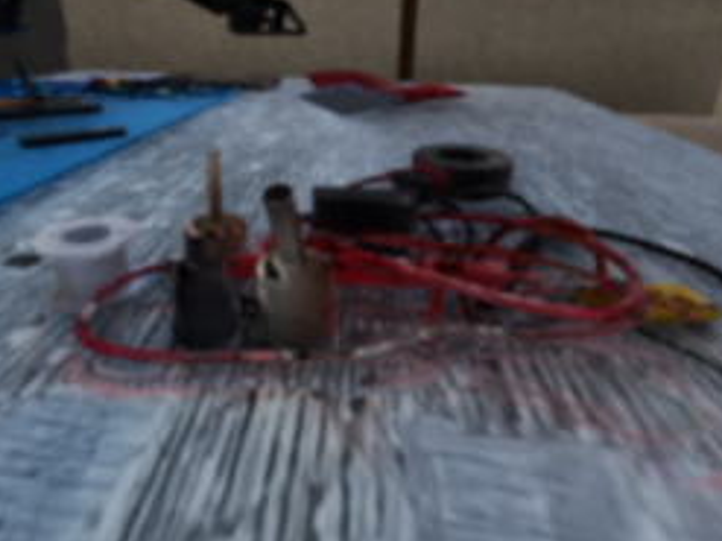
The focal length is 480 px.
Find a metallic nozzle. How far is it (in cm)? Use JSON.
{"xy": [282, 276], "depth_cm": 13.8}
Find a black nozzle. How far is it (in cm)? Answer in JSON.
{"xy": [197, 308], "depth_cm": 13.9}
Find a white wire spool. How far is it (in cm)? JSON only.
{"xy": [103, 258], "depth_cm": 15.9}
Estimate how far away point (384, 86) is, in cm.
67.7
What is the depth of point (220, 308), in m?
0.143
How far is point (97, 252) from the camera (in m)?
0.152
